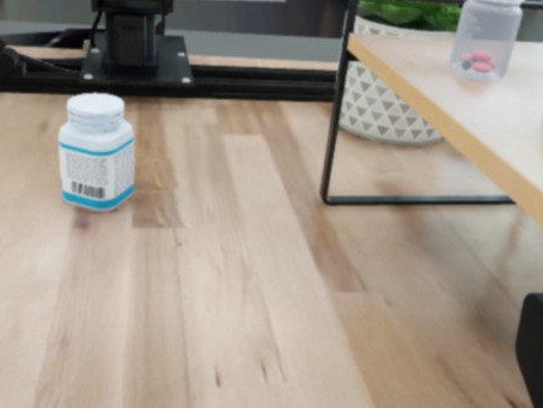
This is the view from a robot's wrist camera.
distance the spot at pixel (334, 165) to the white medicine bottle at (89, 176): 241 millimetres
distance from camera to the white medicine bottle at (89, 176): 455 millimetres
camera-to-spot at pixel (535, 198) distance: 240 millimetres
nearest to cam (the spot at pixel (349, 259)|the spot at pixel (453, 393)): the spot at pixel (453, 393)
